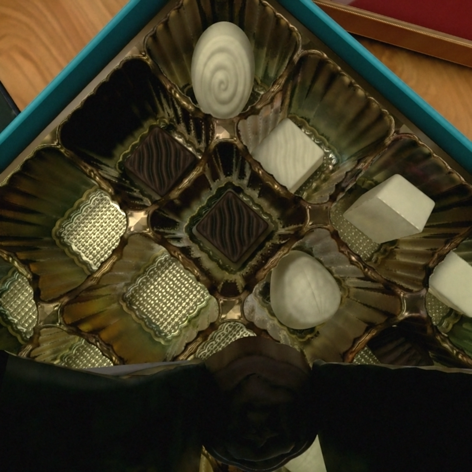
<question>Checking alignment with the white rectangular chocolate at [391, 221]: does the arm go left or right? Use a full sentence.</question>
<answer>The white rectangular chocolate at [391, 221] lies to the gripper's right.</answer>
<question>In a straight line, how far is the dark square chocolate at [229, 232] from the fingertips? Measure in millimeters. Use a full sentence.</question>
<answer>The distance separating the dark square chocolate at [229, 232] from the fingertips is 73 mm.</answer>
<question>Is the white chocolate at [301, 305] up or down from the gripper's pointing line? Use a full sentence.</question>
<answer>For pointing at the white chocolate at [301, 305], the required vertical shift in the gripper frame is down.</answer>
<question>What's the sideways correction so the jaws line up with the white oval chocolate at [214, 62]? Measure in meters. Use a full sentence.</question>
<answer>I need to move sideways to line up with the white oval chocolate at [214, 62], and the move is 0.013 m to the left.</answer>
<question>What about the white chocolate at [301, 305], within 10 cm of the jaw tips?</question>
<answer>yes</answer>
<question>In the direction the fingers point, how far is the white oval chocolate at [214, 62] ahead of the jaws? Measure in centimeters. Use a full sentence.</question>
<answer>Depth-wise, along the approach, the white oval chocolate at [214, 62] lies in front of the fingers by 8.9 cm.</answer>
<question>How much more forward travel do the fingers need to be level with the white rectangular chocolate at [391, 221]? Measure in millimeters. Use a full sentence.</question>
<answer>In the gripper's forward direction, the gap from the tips to the white rectangular chocolate at [391, 221] measures 66 mm.</answer>
